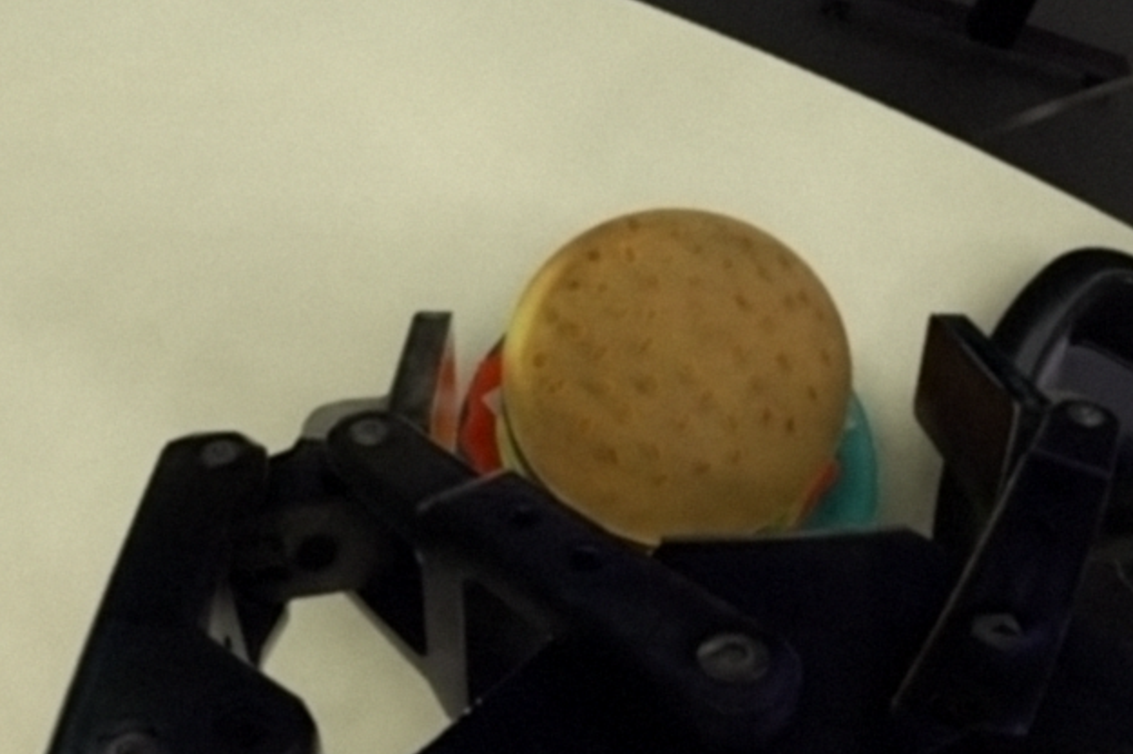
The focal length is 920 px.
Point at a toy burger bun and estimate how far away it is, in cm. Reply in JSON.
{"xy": [671, 321], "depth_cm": 15.7}
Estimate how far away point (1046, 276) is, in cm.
21.9
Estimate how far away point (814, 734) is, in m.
0.069
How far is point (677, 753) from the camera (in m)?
0.068
